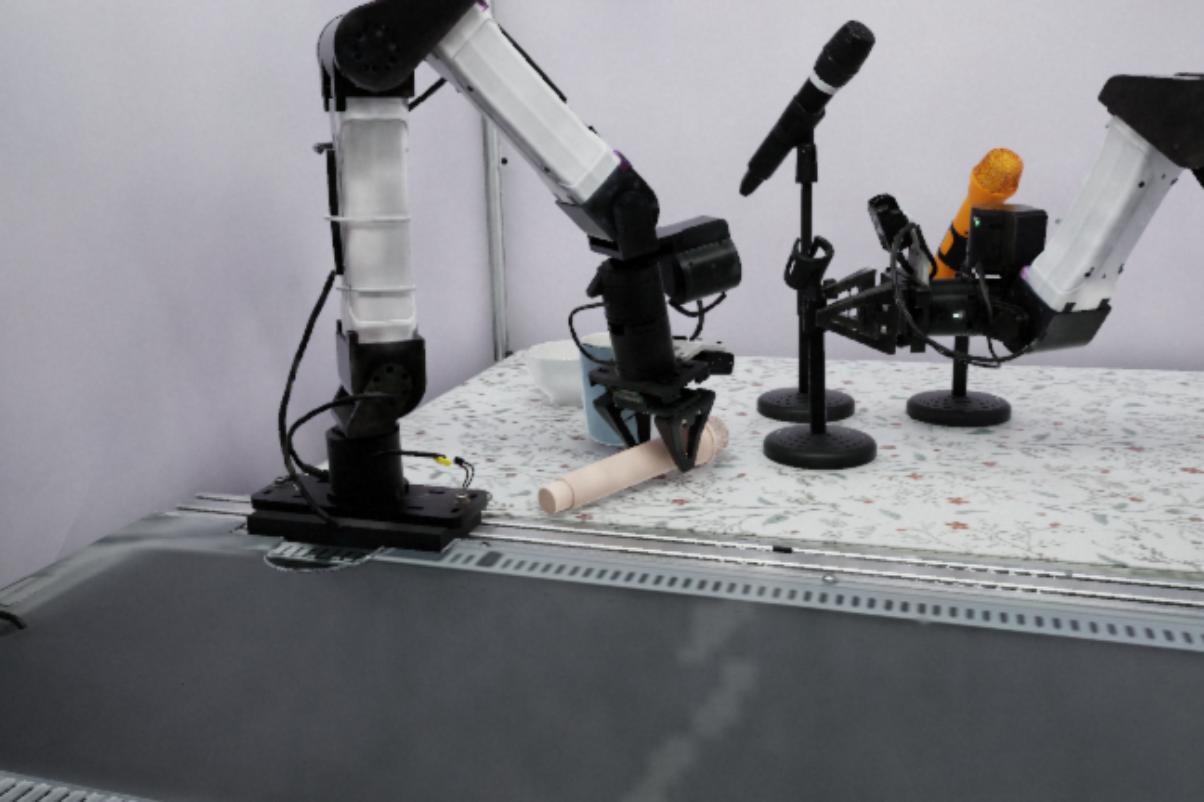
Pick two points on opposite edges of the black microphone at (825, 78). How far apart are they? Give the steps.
Physical size ≈ 10.2 cm
Edge pixels: (804, 107), (865, 26)
Apparent size = √((865 - 804)² + (107 - 26)²) = 101 px
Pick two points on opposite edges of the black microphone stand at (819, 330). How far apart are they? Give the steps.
Physical size ≈ 23.0 cm
Edge pixels: (819, 236), (819, 469)
Apparent size = 469 - 236 = 233 px
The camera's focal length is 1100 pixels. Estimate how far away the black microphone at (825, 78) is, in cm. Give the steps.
Depth = focal length × physical size / apparent size = 1100 × 10.2 / 101 = 111.1 cm
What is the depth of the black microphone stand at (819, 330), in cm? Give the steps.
Depth = focal length × physical size / apparent size = 1100 × 23.0 / 233 = 108.6 cm
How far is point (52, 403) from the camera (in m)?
0.894
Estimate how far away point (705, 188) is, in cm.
159.2
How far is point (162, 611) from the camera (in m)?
0.801
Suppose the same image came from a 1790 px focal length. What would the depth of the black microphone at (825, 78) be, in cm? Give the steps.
Depth = focal length × physical size / apparent size = 1790 × 10.2 / 101 = 180.8 cm
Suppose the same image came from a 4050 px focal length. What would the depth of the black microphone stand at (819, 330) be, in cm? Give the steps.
Depth = focal length × physical size / apparent size = 4050 × 23.0 / 233 = 399.8 cm
